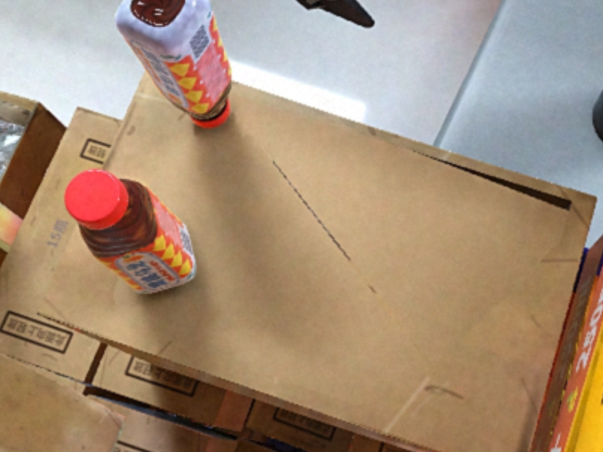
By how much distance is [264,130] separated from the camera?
33.80 inches

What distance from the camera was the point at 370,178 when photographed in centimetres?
83.7

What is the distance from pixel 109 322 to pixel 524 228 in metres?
0.380

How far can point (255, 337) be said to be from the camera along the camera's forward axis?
2.656 ft

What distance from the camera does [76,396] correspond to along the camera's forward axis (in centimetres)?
81.0

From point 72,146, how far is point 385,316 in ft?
2.174

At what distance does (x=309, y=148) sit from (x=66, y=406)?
1.017ft

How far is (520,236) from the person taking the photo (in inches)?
31.87

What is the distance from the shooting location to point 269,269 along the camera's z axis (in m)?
0.824

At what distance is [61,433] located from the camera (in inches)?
32.21

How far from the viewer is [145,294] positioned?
2.720 feet

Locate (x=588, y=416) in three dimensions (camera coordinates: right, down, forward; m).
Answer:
(0.222, 0.148, 0.691)

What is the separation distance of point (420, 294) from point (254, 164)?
0.196 metres

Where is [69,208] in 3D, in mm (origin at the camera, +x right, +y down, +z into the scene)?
(-156, -13, 632)

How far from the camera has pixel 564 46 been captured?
4.905 ft

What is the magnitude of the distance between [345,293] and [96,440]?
0.247 meters

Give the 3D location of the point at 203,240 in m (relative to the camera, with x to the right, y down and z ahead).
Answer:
(-0.088, 0.013, 0.837)
